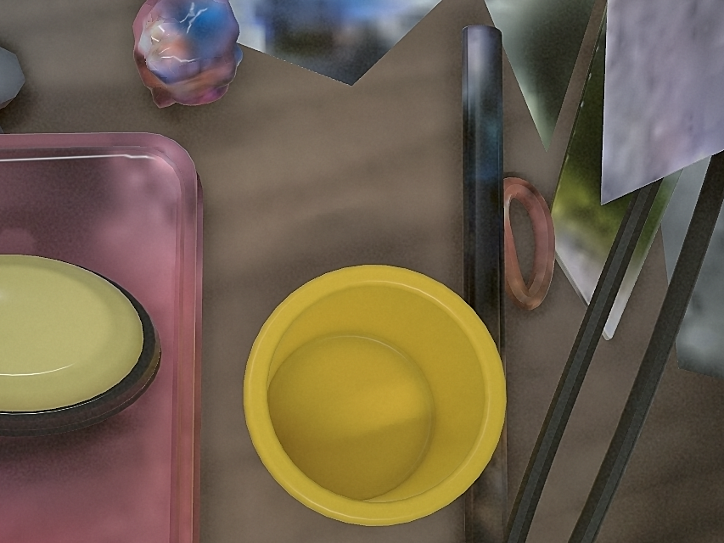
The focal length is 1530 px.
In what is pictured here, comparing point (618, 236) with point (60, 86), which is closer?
point (618, 236)

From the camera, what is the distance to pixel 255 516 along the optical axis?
521 millimetres

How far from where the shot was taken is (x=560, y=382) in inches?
19.28

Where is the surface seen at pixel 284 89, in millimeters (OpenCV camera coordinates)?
(-28, -67, 564)

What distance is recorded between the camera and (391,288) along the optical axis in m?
0.499

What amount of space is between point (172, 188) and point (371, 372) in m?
0.104

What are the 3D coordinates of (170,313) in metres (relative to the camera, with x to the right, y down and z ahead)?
(-0.059, 0.013, 0.473)

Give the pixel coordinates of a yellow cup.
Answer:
(390, 446)

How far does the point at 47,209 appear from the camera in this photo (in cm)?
47.3

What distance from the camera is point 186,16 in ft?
1.702

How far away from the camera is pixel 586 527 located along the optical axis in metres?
0.467

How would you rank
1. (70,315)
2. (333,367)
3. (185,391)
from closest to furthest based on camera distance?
(70,315) → (185,391) → (333,367)

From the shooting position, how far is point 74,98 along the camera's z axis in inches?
21.50

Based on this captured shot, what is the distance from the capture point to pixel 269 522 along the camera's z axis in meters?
0.522

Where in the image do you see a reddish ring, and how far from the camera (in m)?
(515, 284), 0.553 m

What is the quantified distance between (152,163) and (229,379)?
89mm

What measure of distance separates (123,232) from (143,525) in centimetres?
9.1

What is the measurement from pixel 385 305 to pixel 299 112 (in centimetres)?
9.1

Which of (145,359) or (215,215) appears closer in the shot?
(145,359)
